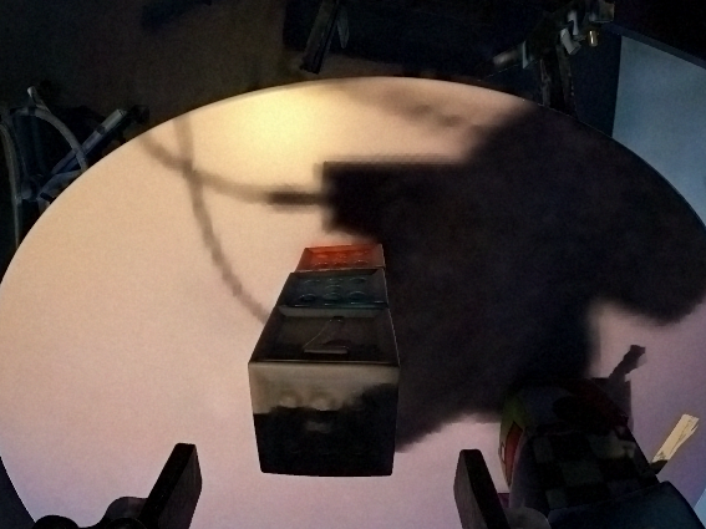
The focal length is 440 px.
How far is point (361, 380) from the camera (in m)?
0.150
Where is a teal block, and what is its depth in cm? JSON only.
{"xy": [339, 286], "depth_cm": 22.7}
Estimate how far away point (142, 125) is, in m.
1.306
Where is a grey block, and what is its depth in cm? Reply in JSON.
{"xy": [319, 364], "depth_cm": 14.8}
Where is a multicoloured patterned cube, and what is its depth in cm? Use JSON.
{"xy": [577, 393], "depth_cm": 29.8}
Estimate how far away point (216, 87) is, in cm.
131.7
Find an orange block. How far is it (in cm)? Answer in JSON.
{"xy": [335, 260], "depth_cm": 27.7}
